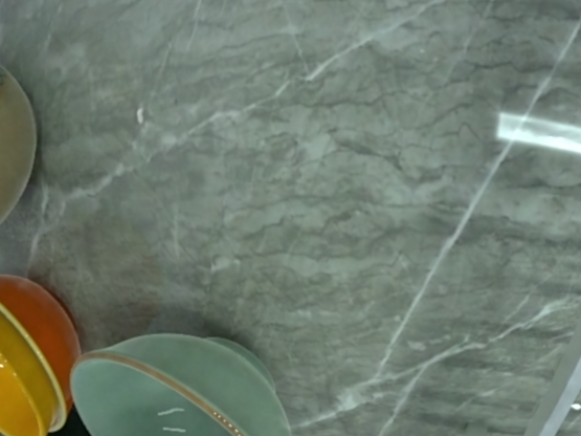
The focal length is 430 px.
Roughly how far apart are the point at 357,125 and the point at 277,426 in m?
0.125

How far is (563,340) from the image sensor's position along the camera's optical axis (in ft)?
0.576

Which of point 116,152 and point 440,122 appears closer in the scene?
point 440,122

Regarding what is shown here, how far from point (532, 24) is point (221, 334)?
0.214 m

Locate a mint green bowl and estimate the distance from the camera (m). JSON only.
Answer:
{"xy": [169, 416], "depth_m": 0.217}

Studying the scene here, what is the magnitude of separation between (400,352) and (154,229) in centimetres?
14.2

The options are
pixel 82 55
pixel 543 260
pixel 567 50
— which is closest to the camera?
pixel 567 50

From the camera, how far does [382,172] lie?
0.580 ft

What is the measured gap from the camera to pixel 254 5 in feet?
0.547

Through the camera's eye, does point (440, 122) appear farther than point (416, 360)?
No

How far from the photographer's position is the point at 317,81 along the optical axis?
0.171 meters

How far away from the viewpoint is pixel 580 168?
0.150 meters

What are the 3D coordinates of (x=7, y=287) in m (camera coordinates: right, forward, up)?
(-0.166, 0.214, -0.035)

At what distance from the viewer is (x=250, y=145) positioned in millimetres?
189

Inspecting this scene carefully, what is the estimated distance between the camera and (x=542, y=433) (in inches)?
4.64

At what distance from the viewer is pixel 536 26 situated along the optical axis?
138mm

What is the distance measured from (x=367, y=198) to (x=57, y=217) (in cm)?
18.3

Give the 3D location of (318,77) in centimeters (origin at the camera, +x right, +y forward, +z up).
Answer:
(1.1, 17.1, 5.8)
